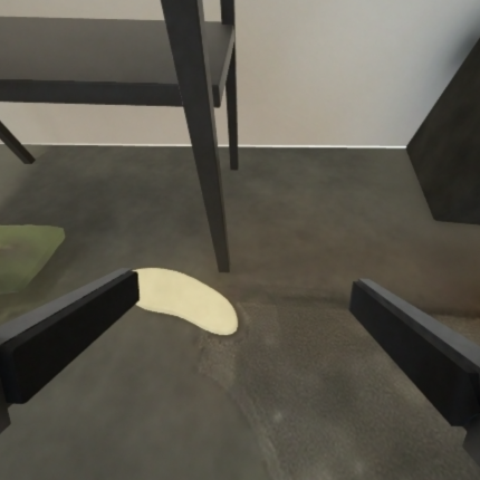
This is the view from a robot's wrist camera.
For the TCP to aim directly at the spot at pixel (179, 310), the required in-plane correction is 16 cm to the left and 21 cm down.
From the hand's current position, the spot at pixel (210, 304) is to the left.
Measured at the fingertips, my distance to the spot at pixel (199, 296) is 43 cm.
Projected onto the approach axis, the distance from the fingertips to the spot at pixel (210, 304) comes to 36 cm.
